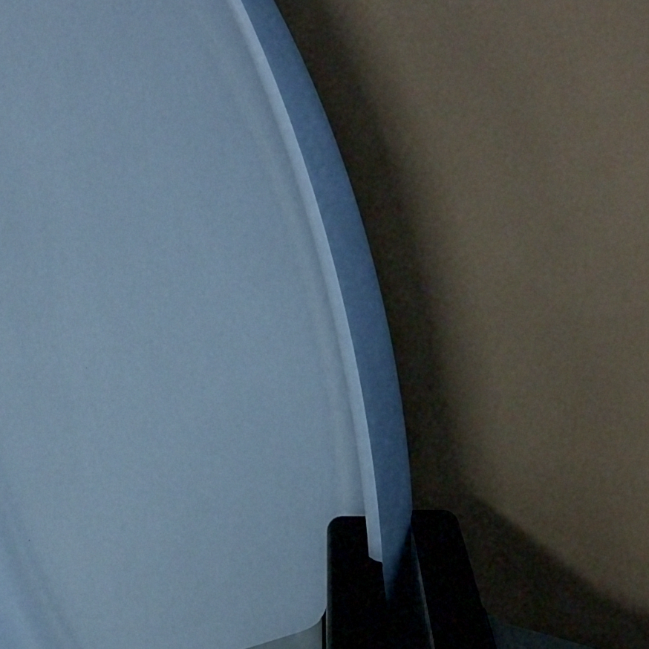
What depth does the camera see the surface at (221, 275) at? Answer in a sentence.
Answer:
It's 156 mm away.
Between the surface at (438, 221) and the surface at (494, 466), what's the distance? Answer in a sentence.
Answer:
They're about 34 mm apart.
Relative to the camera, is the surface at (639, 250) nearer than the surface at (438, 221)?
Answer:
yes
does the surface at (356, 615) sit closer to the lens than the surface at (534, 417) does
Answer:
yes
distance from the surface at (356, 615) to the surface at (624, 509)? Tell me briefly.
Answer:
About 35 mm, straight-line.
